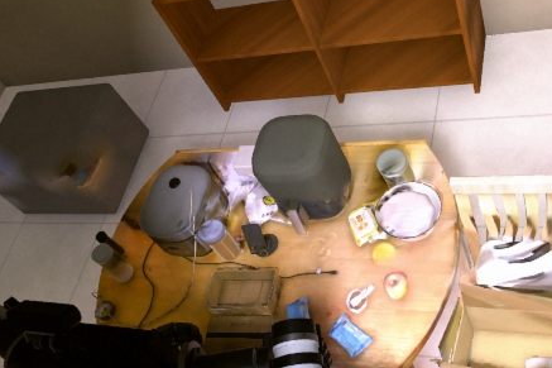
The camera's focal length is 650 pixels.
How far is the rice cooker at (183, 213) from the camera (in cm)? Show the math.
Real size ≈ 32.1 cm
Edge pixels: (165, 252), (205, 169)
Size in the image = sqrt((205 - 165)^2 + (252 - 169)^2) = 92 px
Depth = focal length * real size / size in the image = 650 * 32.1 / 92 = 226.8 cm
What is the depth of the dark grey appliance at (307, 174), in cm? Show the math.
Real size ≈ 37.9 cm
Edge pixels: (272, 118), (333, 217)
Size in the image = sqrt((333 - 272)^2 + (217 - 118)^2) = 116 px
Depth = focal length * real size / size in the image = 650 * 37.9 / 116 = 212.4 cm
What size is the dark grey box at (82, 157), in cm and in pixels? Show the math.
Real size ≈ 82.8 cm
Edge pixels: (5, 114), (128, 183)
Size in the image = sqrt((128 - 5)^2 + (183 - 114)^2) = 141 px
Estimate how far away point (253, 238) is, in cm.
214.8
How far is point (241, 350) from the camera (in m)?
1.345
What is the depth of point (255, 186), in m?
2.297
